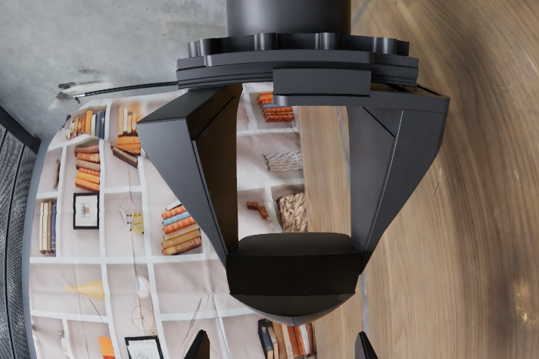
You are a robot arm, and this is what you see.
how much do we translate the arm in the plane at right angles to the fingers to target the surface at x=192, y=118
2.8 centimetres left and 10.1 centimetres up

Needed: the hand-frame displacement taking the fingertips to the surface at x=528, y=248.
21.2 centimetres right, 0.4 centimetres up and 4.2 centimetres forward

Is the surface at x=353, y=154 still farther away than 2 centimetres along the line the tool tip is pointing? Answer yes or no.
yes

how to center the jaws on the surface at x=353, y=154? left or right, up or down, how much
3.7 centimetres right and 7.8 centimetres up

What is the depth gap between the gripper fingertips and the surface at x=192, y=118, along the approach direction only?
approx. 0.9 centimetres

